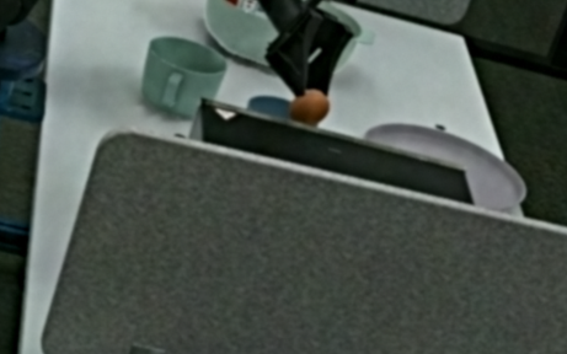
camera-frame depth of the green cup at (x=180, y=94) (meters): 3.15
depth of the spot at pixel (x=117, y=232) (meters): 2.36
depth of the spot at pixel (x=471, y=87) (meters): 3.67
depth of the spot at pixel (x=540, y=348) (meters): 2.49
